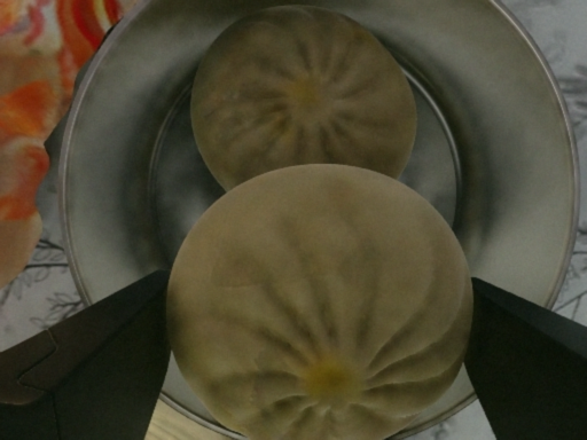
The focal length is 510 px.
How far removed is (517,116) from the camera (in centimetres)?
12.4

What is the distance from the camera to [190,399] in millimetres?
112

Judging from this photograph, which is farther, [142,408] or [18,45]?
[18,45]

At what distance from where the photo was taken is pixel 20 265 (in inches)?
5.42

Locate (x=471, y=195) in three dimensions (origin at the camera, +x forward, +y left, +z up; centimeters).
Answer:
(15.6, -5.5, 0.8)

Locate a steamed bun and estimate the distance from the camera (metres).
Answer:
[297, 348], 0.081 metres

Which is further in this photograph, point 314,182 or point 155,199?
point 155,199

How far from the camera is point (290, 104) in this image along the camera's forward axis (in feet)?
0.38

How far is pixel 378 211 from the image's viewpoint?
0.08 meters

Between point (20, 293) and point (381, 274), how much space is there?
12.9cm

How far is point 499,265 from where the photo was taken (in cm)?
13.5

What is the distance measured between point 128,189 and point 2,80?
1.68 inches

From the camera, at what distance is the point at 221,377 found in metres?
0.09

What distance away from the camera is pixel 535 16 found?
0.16 metres

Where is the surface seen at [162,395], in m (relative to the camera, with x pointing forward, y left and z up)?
(0.107, 0.028, -0.037)

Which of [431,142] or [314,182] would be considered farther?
[431,142]

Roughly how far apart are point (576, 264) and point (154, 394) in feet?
0.47

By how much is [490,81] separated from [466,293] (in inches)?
2.44
